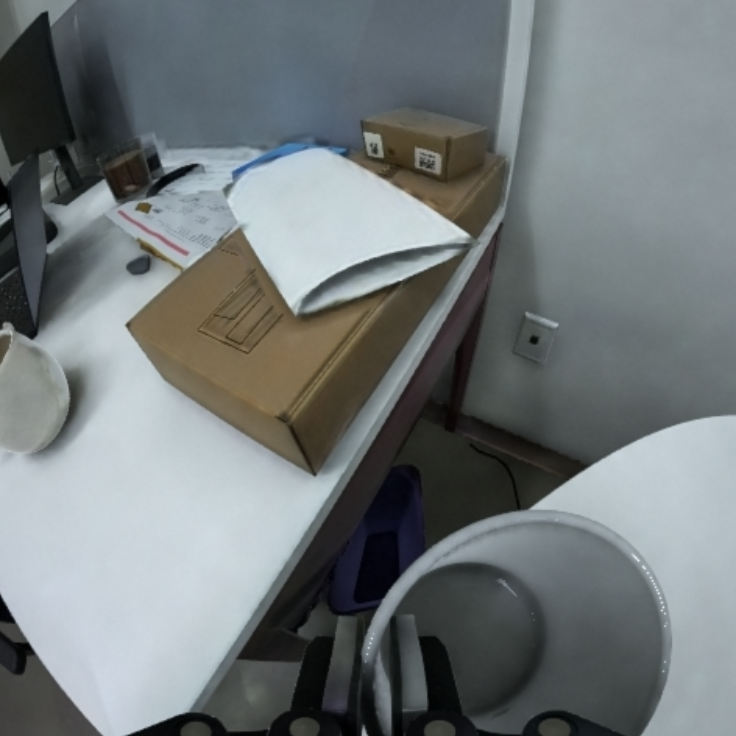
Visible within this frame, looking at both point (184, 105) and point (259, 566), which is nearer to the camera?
point (259, 566)

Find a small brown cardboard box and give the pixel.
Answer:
(415, 150)

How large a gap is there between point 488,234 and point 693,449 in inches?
13.71

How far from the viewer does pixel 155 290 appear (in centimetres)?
41.4

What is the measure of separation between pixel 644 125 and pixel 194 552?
0.66m

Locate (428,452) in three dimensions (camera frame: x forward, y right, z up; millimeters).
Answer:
(1053, 172, -245)

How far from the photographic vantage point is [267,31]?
417 mm

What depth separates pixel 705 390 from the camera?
523 millimetres

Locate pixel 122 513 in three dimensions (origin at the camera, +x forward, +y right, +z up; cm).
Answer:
(24.6, -20.2, -11.8)

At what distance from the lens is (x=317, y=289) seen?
25.9 centimetres

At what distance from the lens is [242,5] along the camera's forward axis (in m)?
0.39

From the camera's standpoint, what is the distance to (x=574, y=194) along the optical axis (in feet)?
1.48

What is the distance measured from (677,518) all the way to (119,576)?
44.1 centimetres

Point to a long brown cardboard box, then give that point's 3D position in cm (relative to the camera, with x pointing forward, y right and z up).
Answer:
(240, 317), at (25.4, -9.0, 3.6)

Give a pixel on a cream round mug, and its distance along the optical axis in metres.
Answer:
[11,379], 0.228 metres

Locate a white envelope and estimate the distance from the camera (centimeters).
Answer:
(382,230), 26.7 centimeters

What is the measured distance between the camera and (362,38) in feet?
1.25

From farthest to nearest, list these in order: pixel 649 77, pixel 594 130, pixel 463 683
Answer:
pixel 594 130 → pixel 649 77 → pixel 463 683

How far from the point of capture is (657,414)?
2.088 feet

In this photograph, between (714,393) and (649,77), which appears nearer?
(649,77)

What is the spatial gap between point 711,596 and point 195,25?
3.417 feet
